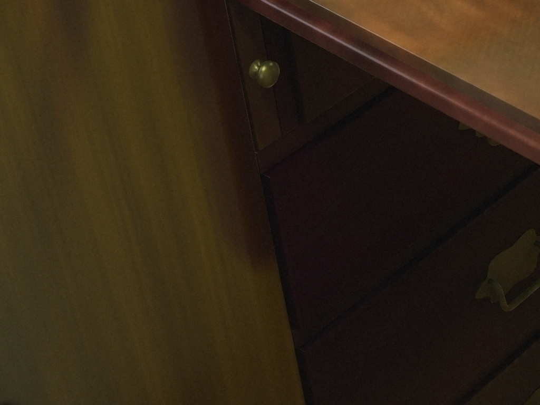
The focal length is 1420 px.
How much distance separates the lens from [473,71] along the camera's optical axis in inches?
27.16

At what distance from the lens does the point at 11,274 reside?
121.9 cm

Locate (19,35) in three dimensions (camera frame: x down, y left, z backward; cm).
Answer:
(-11.3, 17.0, -96.4)

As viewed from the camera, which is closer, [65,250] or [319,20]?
[319,20]

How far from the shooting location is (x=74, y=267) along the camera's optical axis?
43.55 inches

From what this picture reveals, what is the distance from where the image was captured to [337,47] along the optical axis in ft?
2.410

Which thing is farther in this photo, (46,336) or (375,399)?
(46,336)

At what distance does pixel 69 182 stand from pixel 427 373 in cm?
30.1

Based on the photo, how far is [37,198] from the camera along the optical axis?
108.9 cm

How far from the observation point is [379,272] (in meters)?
0.983

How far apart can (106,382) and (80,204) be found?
0.212m

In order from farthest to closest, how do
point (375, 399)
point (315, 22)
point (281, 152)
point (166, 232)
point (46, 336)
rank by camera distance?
1. point (46, 336)
2. point (375, 399)
3. point (166, 232)
4. point (281, 152)
5. point (315, 22)

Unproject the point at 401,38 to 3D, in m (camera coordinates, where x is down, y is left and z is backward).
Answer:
(-0.083, -0.066, -0.714)

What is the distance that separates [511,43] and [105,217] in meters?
0.400

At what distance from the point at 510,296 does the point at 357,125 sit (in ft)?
0.891

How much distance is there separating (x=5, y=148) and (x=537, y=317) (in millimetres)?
444

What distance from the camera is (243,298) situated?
3.019ft

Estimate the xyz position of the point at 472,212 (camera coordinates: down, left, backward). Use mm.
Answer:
(8, -148, -1038)

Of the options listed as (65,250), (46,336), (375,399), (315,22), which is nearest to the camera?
(315,22)

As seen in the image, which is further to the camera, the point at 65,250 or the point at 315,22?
the point at 65,250

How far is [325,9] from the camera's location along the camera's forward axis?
739mm

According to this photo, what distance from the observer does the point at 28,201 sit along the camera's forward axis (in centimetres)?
110.5

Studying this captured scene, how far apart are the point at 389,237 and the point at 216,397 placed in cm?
18.2
